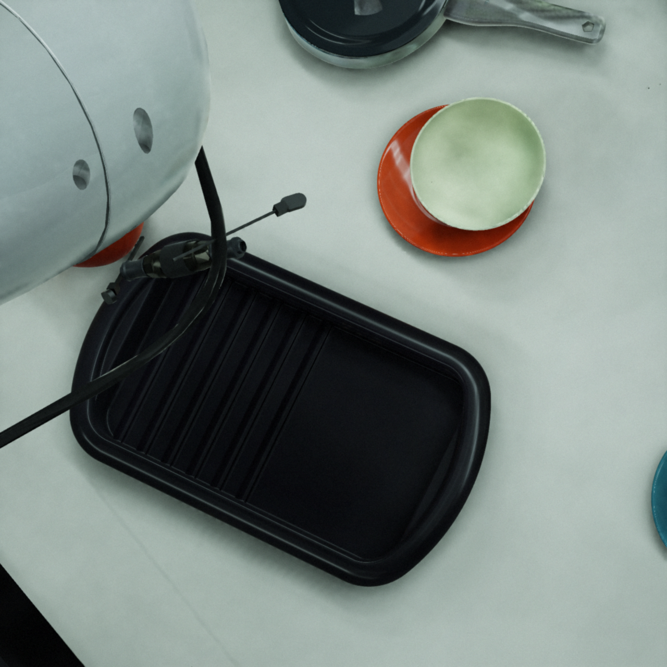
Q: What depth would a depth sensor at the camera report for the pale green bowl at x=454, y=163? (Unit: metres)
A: 1.24 m.
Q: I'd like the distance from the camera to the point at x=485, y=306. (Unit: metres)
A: 1.23 m.
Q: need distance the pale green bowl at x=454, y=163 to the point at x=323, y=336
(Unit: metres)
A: 0.13 m.
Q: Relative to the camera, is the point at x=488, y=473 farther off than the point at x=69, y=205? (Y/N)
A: Y.
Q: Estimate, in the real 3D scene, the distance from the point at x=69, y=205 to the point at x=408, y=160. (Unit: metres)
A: 0.60 m.
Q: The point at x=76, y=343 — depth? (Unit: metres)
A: 1.28 m.
